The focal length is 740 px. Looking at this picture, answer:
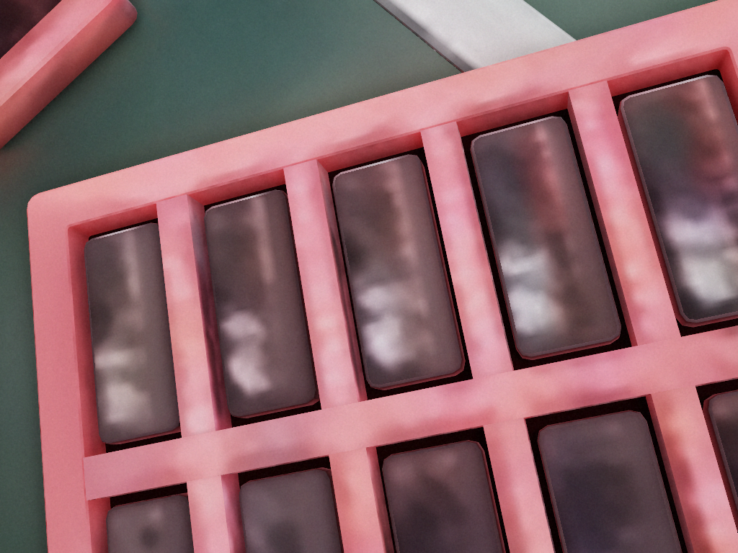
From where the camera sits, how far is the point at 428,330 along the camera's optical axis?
0.35 metres

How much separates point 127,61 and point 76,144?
60 mm

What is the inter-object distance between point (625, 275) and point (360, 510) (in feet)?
0.52

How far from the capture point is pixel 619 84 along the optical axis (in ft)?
1.16

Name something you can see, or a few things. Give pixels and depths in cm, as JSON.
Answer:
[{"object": "phone", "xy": [386, 276], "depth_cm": 36.2}]

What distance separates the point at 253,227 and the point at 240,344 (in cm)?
6.2

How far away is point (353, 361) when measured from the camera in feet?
1.16

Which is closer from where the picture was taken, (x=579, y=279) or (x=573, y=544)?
(x=573, y=544)

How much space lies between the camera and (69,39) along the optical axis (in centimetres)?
43.3

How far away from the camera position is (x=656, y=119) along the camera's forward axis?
346 millimetres

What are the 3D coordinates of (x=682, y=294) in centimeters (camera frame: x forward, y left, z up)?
(32.7, -13.9, -0.8)

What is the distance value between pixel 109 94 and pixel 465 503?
1.038 ft

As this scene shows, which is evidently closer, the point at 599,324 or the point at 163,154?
the point at 599,324

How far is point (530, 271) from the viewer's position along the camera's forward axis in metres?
0.35

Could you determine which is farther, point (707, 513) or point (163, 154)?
point (163, 154)

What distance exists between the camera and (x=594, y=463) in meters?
0.32

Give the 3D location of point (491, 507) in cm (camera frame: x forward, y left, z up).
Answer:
(32.8, -5.5, -10.3)

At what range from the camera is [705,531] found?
299 mm
